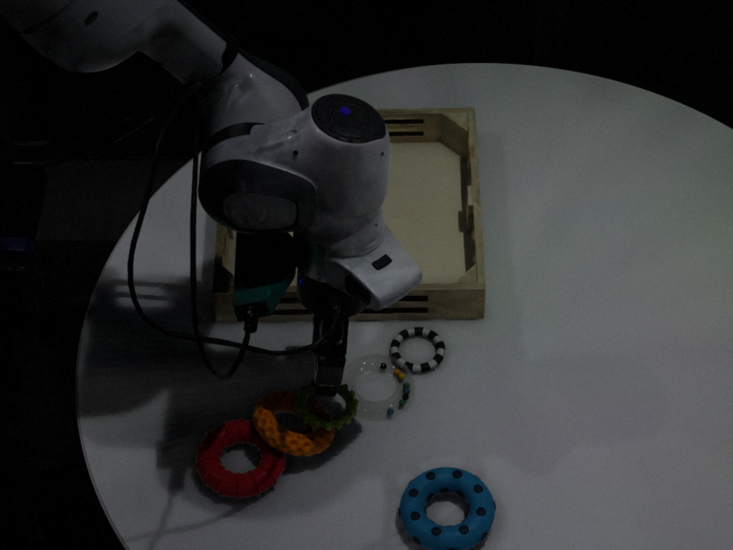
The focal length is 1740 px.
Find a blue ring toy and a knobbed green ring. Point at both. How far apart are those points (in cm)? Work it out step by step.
Blue ring toy: pixel (424, 483), depth ≈ 177.5 cm
Knobbed green ring: pixel (310, 419), depth ≈ 181.5 cm
Offset across the image ≈ 13.3 cm
Depth offset = 181.5 − 177.5 = 4.0 cm
Total distance = √(offset across the image² + depth offset²) = √(13.3² + 4.0²) = 13.9 cm
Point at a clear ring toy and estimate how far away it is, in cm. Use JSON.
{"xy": [369, 413], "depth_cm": 184.4}
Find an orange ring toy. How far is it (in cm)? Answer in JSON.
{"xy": [279, 433], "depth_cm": 179.3}
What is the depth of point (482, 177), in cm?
208.6
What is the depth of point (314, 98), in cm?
217.8
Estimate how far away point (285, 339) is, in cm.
193.3
